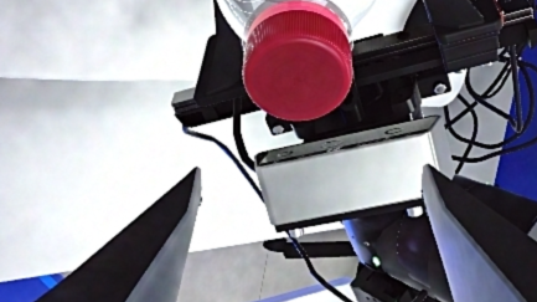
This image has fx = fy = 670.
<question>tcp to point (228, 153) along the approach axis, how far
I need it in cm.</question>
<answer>19.7 cm.</answer>
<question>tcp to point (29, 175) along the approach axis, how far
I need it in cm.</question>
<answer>20.1 cm.</answer>
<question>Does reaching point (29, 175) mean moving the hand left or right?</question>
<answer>Left.</answer>
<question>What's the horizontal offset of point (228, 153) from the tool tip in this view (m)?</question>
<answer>Left: 0.042 m.</answer>
